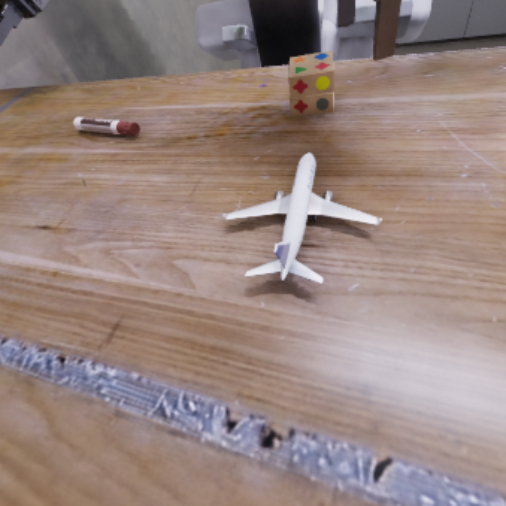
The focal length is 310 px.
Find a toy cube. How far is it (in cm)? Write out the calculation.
Location: (315, 99)
Edge pixels: (309, 54), (313, 114)
Span in the image = √((313 - 309)² + (114 - 54)²) = 60 px
Actual span ≈ 6.8 cm
Distance = focal length · actual span / span in the image = 310 · 6.8 / 60 = 35.1 cm
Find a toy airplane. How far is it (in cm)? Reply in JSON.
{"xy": [294, 203], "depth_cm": 25.4}
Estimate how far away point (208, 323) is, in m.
0.229
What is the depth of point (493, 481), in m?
0.146
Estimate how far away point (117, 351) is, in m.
0.230
